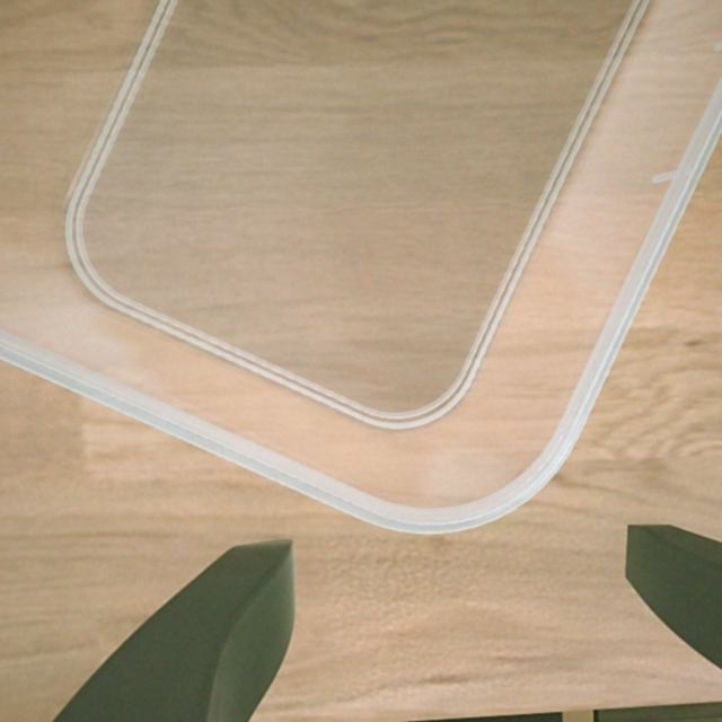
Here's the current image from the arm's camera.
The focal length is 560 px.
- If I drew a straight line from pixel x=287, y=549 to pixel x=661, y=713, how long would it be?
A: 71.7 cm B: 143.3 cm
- B
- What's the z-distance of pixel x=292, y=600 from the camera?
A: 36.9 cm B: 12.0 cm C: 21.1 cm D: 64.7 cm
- B
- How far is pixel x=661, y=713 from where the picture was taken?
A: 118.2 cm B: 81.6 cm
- A
